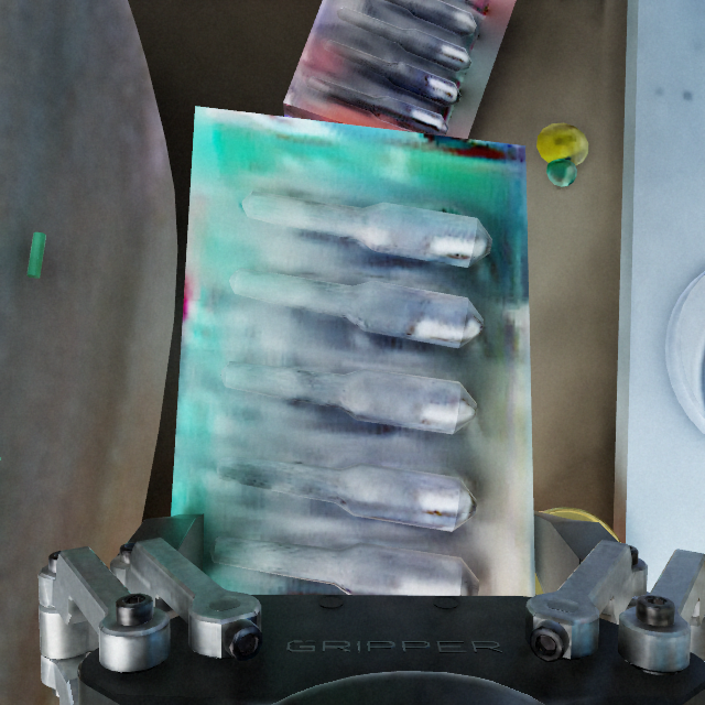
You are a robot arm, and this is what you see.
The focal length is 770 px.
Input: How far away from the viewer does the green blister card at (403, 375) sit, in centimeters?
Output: Roughly 20.2 cm.
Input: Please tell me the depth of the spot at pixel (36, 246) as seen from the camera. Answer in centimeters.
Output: Approximately 20.6 cm.
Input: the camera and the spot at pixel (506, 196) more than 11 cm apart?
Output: Yes
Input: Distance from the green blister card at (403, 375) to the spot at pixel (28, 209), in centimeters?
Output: Best guess: 11.2 cm.
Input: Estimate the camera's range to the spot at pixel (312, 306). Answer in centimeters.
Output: Close to 20.4 cm.
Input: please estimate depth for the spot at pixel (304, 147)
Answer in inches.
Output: 8.4 in from the camera.
